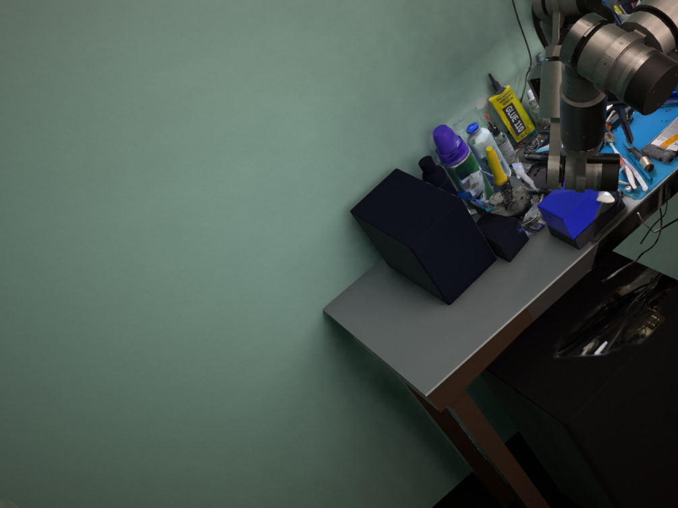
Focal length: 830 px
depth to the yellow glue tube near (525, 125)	1.9 metres
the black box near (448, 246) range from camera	1.6 metres
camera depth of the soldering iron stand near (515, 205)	1.7 metres
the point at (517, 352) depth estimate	1.7 metres
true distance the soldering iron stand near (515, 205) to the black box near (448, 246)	0.2 metres
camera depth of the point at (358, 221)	1.8 metres
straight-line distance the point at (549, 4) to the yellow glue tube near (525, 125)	0.5 metres
